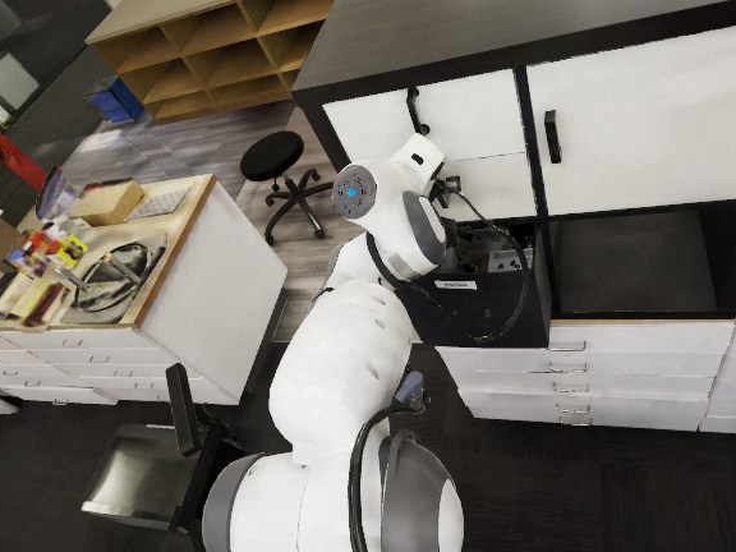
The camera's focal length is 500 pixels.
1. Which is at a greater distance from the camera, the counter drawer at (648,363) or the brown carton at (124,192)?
the brown carton
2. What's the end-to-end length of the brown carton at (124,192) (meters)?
0.33 m
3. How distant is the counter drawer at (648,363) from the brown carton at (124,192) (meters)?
2.20 m
